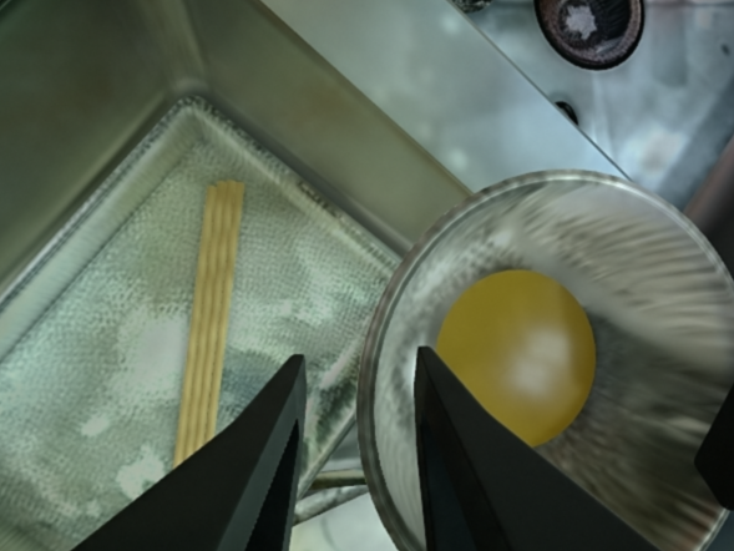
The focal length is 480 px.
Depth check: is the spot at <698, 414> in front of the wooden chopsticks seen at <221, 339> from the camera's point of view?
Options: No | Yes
Yes

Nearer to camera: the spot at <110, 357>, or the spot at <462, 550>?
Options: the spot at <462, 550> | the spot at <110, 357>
the spot at <462, 550>

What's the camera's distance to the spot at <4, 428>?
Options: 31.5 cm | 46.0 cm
31.5 cm

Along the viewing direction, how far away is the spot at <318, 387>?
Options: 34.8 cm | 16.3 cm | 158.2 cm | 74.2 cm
34.8 cm

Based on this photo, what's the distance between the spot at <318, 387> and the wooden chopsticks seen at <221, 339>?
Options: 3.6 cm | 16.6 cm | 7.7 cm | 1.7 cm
7.7 cm

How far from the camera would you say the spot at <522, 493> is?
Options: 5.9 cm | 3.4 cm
5.9 cm

